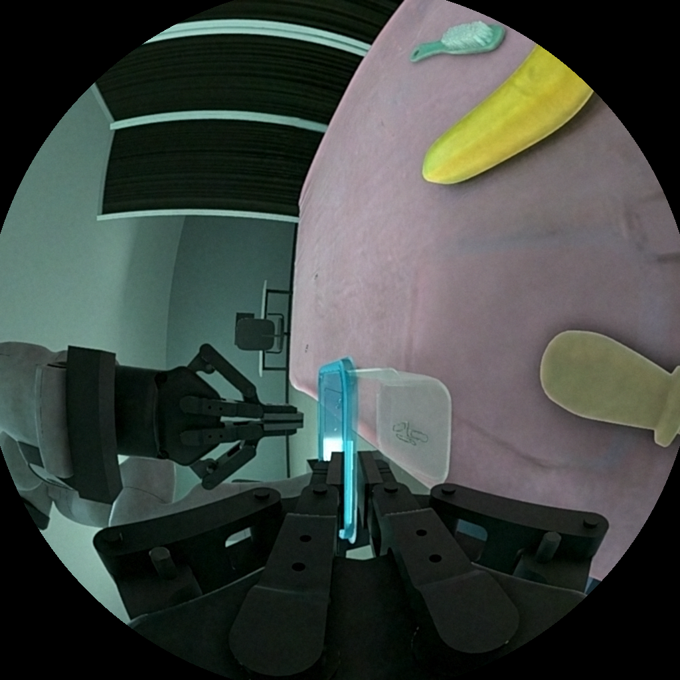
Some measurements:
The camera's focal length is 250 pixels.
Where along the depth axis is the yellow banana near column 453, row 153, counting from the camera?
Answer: Around 108 mm
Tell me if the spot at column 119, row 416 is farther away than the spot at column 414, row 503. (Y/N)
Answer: Y
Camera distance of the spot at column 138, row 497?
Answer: Around 238 mm
